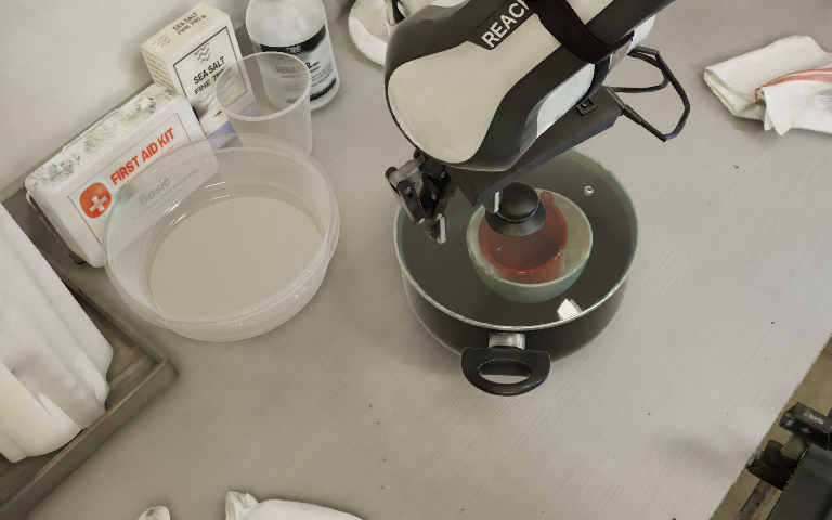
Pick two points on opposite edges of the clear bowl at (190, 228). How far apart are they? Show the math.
Actual span ≈ 26.0 cm
Edges: (105, 267), (333, 191)
Span in the image = √((333 − 105)² + (267 − 191)²) = 240 px
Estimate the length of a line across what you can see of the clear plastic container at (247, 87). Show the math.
Actual span ≈ 11.0 cm
Edges: (215, 102), (309, 102)
Span in the image = 309 − 215 = 94 px
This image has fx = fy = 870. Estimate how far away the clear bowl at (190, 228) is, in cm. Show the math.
Depth = focal length × actual span / span in the image = 870 × 26.0 / 240 = 94.2 cm
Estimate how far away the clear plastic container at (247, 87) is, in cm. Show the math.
Depth = focal length × actual span / span in the image = 870 × 11.0 / 94 = 101.8 cm
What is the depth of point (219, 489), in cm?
85.7
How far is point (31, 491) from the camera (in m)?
0.844
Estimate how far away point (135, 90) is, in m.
1.068
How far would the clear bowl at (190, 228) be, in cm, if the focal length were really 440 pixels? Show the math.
Depth = focal length × actual span / span in the image = 440 × 26.0 / 240 = 47.7 cm
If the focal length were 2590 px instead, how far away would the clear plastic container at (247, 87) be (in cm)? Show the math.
Depth = focal length × actual span / span in the image = 2590 × 11.0 / 94 = 303.1 cm
